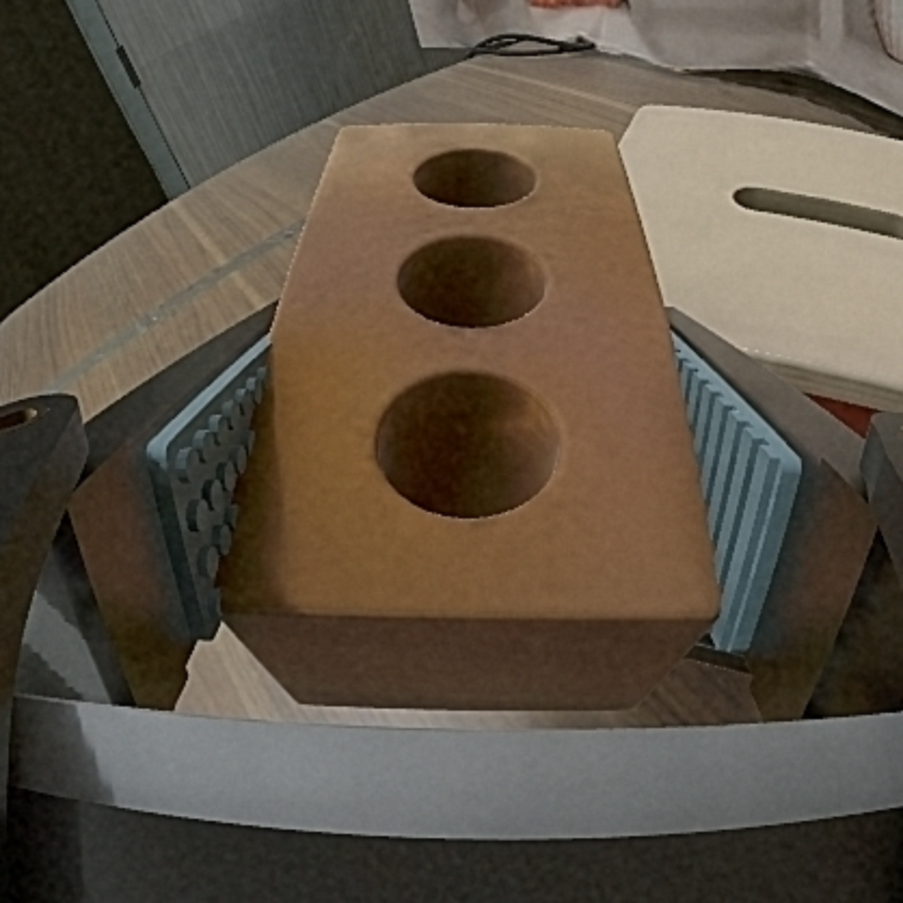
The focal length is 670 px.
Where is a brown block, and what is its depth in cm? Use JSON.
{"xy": [497, 495], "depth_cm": 10.2}
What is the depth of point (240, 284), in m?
0.411
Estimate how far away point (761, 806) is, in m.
0.022
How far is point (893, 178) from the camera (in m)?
0.171
